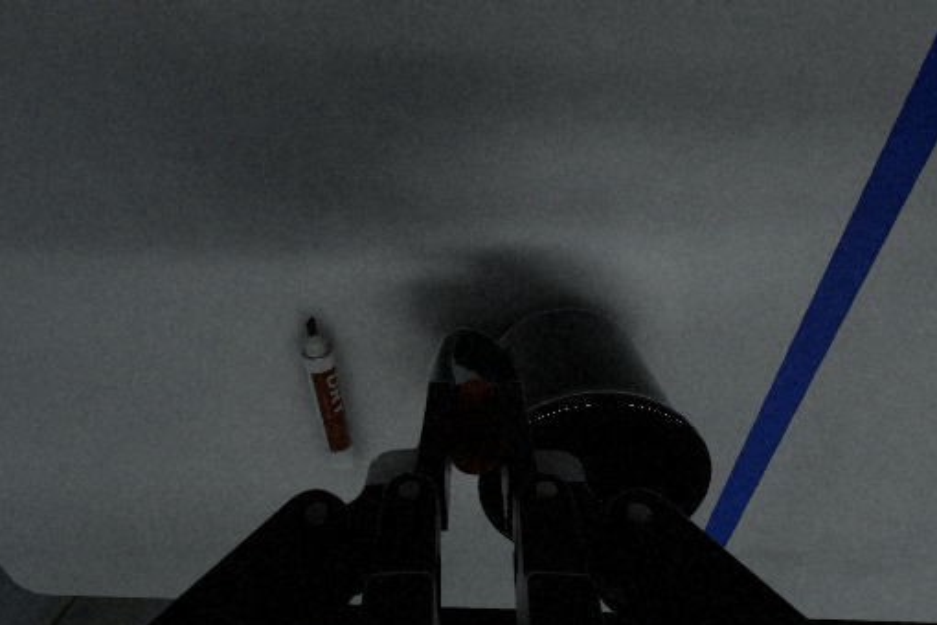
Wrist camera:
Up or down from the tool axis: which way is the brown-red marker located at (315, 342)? You'd move down.
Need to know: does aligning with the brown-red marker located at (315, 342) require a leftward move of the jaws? yes
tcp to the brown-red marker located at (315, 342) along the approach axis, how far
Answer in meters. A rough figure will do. About 0.11 m along the axis.
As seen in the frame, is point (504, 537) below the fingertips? Yes.
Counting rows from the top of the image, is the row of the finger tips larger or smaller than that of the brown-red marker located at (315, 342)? The row number is larger for the finger tips.
